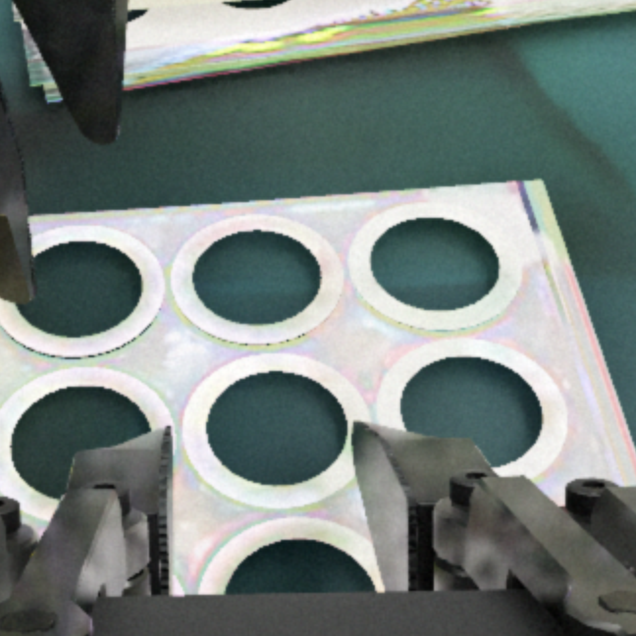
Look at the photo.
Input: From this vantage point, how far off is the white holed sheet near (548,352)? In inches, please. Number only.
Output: 10.5
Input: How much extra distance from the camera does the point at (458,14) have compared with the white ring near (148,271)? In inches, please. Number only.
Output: 2.2
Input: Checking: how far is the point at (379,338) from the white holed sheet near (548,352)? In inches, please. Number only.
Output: 1.2
